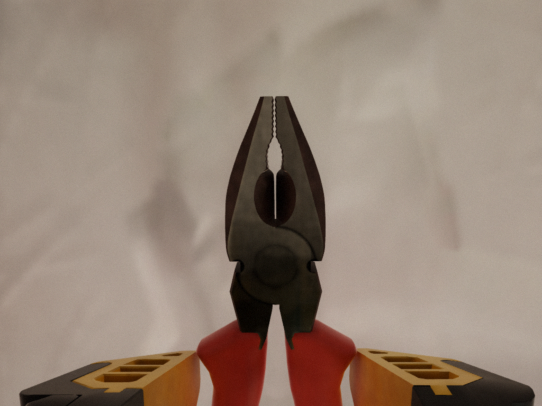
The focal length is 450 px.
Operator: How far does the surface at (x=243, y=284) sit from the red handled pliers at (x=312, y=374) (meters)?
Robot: Looks like 0.037 m.
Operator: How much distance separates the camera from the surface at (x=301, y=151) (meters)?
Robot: Roughly 0.135 m from the viewpoint.
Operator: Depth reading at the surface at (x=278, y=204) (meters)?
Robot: I'd estimate 0.146 m.
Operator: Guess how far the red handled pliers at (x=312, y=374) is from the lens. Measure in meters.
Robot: I'd say 0.144 m.
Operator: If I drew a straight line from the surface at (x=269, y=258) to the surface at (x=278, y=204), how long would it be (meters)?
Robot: They're about 0.018 m apart.
